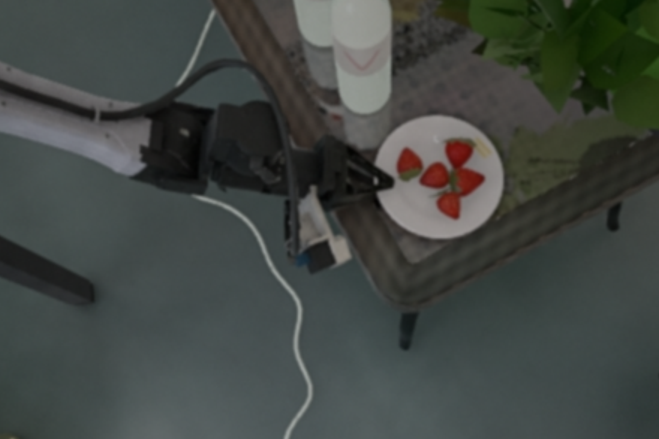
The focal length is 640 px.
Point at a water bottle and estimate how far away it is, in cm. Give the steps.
Position in the image: (357, 14)
Edges: (330, 30), (390, 30)
Apparent size = 390 − 330 = 60 px
Actual size ≈ 6.2 cm
Distance from the camera = focal length × actual size ÷ apparent size = 640 × 6.2 ÷ 60 = 66.1 cm
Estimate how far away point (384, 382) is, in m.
1.414
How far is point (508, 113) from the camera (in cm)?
80.1
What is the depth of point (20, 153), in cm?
158.1
